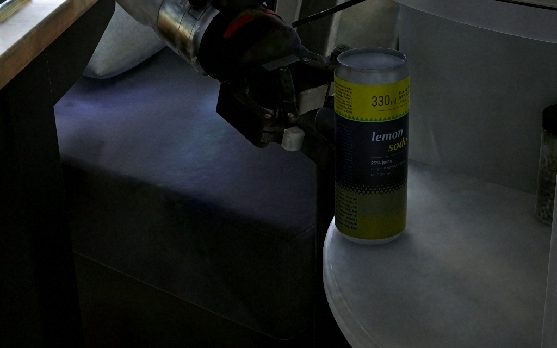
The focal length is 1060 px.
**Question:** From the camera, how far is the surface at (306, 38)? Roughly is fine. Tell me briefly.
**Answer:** I'd estimate 5 feet.

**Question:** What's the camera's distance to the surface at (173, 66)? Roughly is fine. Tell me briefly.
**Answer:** Looks like 6 feet.

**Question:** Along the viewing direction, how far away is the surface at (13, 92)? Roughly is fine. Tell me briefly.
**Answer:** 3 feet.

